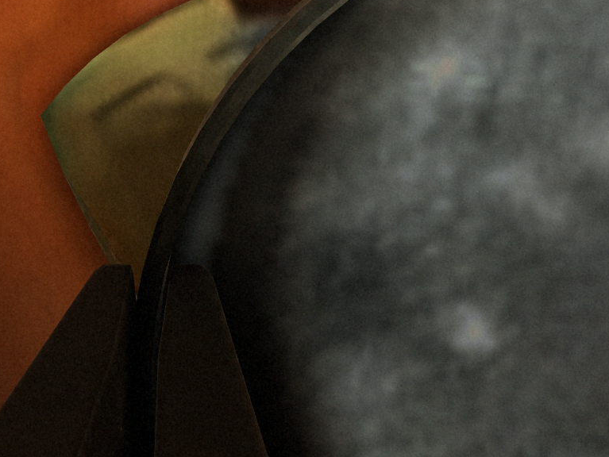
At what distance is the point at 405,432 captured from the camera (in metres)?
0.118

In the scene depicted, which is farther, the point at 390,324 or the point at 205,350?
the point at 390,324

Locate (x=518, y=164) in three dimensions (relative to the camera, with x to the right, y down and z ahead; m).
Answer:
(0.021, -0.006, 0.112)

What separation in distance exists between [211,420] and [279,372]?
3.5cm

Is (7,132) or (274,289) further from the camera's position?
(7,132)

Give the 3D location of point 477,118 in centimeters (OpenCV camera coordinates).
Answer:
(1.7, -1.1, 11.1)

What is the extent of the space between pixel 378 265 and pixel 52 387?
0.132ft

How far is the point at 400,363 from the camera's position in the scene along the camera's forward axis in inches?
4.57

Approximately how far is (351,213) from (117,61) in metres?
0.135

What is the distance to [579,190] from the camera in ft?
0.371

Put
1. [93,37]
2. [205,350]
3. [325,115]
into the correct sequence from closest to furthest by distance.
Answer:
[205,350]
[325,115]
[93,37]

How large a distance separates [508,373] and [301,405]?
21 millimetres

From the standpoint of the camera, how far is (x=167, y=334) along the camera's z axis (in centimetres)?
9.2

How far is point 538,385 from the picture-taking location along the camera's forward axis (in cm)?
11.7

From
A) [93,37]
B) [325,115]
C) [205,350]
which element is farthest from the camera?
[93,37]

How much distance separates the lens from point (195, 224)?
112mm

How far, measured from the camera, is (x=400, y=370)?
0.116 m

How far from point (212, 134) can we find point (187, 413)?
0.093ft

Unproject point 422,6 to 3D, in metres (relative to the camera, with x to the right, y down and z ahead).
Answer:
(0.011, -0.021, 0.109)

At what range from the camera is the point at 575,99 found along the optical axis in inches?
4.37

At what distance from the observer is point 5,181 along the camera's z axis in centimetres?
24.7

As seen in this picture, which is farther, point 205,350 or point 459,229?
point 459,229
